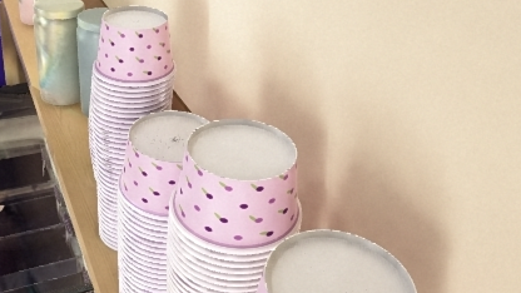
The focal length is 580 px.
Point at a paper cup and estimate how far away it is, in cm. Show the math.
Pixel: (244, 158)
Opposite edges: (179, 182), (296, 182)
Span in the image = 296 - 179 = 117 px
Physical span: about 9.8 cm
Distance from the camera = focal length * physical span / span in the image = 580 * 9.8 / 117 = 48.6 cm
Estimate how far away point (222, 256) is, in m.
0.468
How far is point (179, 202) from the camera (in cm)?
49.2
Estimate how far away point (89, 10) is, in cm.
100.5
